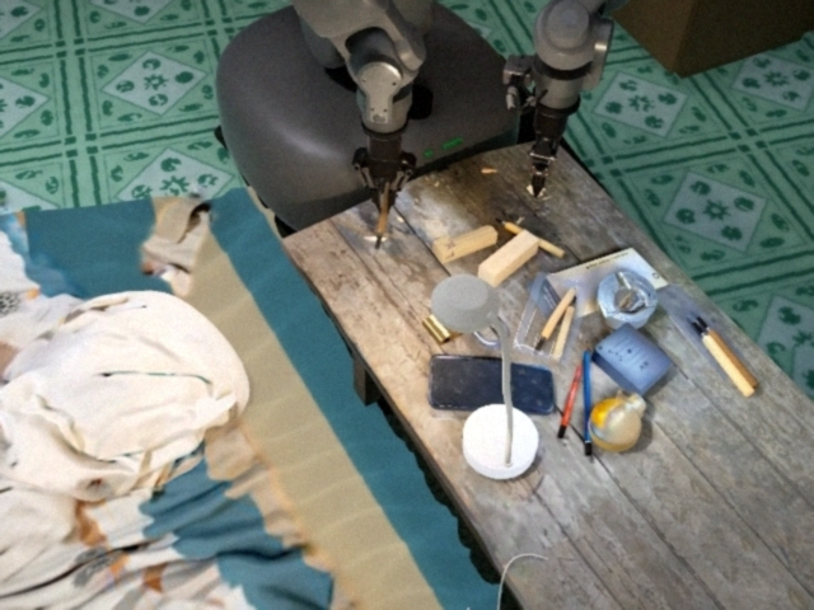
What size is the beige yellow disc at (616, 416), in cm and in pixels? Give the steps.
Physical span ≈ 9.1 cm
Opposite edges: (608, 451), (623, 390)
Span in pixels = √((623 - 608)² + (451 - 390)²) = 63 px
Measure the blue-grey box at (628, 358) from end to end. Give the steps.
Physical span ≈ 9.3 cm
Opposite edges: (606, 338), (656, 382)
Span in pixels = √((656 - 606)² + (382 - 338)²) = 67 px
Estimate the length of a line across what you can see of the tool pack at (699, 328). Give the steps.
Physical span ≈ 21.2 cm
Opposite edges: (665, 287), (752, 391)
Span in pixels = √((752 - 665)² + (391 - 287)²) = 136 px
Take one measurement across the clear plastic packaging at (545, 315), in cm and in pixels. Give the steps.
Physical span ≈ 8.3 cm
Opposite edges: (525, 309), (579, 325)
Span in pixels = √((579 - 525)² + (325 - 309)²) = 56 px
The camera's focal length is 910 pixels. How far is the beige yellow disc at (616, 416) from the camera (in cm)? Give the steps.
Depth = focal length · physical span / span in pixels = 910 · 9.1 / 63 = 131.4 cm
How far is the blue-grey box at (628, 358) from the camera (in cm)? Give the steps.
Depth = focal length · physical span / span in pixels = 910 · 9.3 / 67 = 126.3 cm
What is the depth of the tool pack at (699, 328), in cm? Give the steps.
Depth = focal length · physical span / span in pixels = 910 · 21.2 / 136 = 141.9 cm
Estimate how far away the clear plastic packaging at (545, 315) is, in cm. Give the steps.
Depth = focal length · physical span / span in pixels = 910 · 8.3 / 56 = 134.9 cm
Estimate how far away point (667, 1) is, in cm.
207.1
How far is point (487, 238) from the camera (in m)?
1.437
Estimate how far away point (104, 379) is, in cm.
150.5
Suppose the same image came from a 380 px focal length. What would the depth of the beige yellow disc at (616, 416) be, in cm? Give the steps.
Depth = focal length · physical span / span in pixels = 380 · 9.1 / 63 = 54.9 cm
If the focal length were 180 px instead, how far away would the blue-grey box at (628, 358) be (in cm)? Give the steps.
Depth = focal length · physical span / span in pixels = 180 · 9.3 / 67 = 25.0 cm
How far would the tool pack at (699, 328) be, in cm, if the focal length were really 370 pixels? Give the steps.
Depth = focal length · physical span / span in pixels = 370 · 21.2 / 136 = 57.7 cm
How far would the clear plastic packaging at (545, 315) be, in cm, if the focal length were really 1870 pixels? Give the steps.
Depth = focal length · physical span / span in pixels = 1870 · 8.3 / 56 = 277.2 cm
